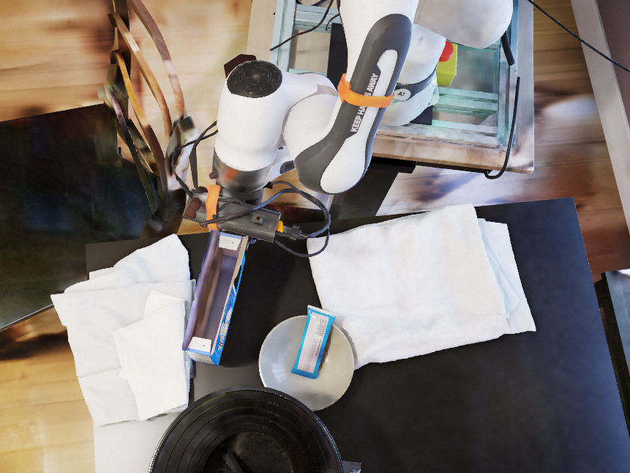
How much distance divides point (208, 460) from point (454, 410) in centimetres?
44.8

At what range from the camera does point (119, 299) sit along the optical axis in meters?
1.26

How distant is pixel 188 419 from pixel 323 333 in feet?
1.05

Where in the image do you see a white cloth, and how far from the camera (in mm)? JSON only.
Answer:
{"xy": [92, 320], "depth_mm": 1251}

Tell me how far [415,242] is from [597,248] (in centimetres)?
110.6

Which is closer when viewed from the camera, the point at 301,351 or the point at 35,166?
the point at 301,351

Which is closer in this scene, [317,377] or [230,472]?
[230,472]

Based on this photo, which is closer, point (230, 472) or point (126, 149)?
point (230, 472)

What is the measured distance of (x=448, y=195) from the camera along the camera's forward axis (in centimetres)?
222.4

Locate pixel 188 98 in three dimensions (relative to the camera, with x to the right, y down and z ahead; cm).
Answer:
(-40.0, -43.5, 224.1)

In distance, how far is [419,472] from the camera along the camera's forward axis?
1251mm

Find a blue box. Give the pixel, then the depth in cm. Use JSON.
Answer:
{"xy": [203, 318], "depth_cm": 118.3}

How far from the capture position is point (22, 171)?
1.65m

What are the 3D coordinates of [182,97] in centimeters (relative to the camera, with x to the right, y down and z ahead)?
(-21.7, -22.8, 116.4)

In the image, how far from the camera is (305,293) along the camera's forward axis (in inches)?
52.12

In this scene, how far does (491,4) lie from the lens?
1.05 metres

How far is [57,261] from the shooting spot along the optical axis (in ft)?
5.25

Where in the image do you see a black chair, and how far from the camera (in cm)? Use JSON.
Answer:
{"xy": [67, 176], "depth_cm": 166.1}

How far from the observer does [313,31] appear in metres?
1.50

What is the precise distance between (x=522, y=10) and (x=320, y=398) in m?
0.94
